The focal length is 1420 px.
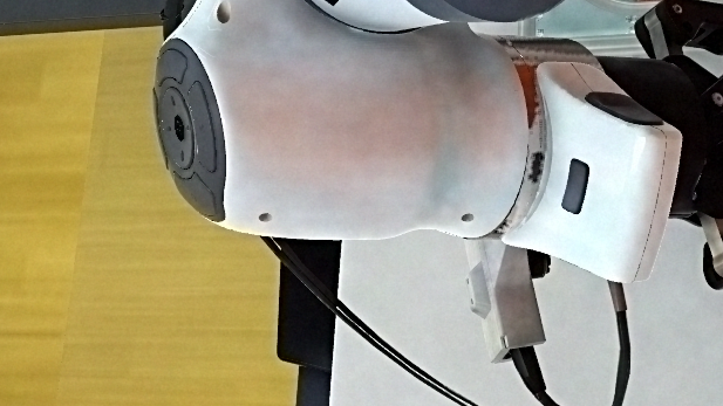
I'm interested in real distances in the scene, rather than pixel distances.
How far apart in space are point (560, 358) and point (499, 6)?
408 mm

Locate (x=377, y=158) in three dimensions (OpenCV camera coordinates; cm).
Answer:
(0.6, -1.7, 53.2)

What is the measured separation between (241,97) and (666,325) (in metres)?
0.402

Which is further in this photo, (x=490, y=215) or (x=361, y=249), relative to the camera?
(x=361, y=249)

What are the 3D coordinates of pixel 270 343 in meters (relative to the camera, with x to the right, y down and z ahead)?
(-0.118, 0.183, 1.875)

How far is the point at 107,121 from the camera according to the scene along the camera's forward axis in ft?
6.731

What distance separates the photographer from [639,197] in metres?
0.540

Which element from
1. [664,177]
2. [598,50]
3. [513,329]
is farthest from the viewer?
[598,50]

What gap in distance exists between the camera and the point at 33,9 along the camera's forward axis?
106.6 cm

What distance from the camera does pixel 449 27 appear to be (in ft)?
1.882

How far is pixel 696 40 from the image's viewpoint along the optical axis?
69.2cm

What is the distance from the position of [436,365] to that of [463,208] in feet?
1.057

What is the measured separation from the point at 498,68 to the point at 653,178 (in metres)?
0.077

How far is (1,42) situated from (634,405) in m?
1.543

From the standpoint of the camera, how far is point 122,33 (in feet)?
6.821

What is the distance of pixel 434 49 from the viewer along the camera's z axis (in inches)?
22.13

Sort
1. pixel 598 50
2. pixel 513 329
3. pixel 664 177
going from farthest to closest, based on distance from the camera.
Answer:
pixel 598 50 > pixel 513 329 > pixel 664 177

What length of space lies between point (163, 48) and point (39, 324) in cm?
152.8

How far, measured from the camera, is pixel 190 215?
77.34 inches

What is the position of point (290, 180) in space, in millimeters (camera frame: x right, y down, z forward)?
(-26, -8, 523)

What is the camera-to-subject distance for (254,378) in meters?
1.871

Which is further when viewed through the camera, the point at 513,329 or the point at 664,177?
the point at 513,329
